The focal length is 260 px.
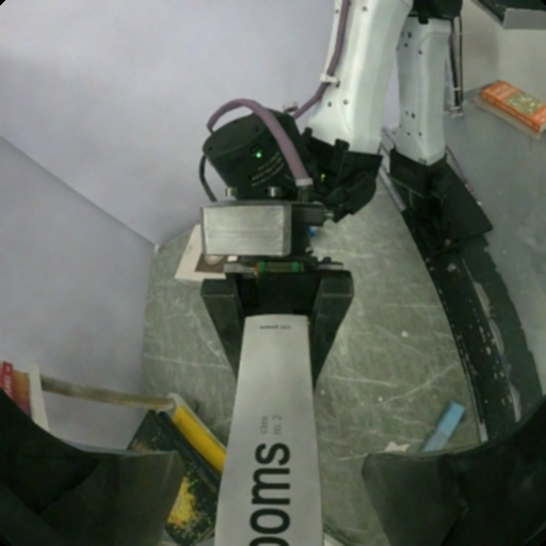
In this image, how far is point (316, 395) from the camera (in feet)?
1.303

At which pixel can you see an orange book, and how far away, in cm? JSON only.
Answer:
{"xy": [509, 98], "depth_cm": 38.1}

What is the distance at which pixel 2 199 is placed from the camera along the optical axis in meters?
0.360

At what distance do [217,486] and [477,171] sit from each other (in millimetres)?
725

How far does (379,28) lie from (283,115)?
0.126 metres

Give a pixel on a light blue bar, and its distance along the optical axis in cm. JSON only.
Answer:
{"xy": [434, 440], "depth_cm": 26.8}

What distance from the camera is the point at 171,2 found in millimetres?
268

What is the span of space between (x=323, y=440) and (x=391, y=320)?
223 millimetres

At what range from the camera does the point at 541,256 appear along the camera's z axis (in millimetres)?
283

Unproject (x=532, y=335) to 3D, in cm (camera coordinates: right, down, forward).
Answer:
(39.6, 9.5, 25.4)

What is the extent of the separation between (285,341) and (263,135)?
138 millimetres

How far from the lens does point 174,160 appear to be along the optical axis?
589 millimetres

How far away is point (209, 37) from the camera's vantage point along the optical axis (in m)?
0.350

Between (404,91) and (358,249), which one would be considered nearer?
(404,91)

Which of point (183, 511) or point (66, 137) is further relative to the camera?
point (66, 137)

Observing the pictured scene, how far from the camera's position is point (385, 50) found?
159 millimetres

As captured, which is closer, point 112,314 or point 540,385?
point 540,385

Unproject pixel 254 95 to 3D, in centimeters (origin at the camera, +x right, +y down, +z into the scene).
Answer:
(-4.0, -38.1, 47.6)

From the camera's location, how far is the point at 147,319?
689mm
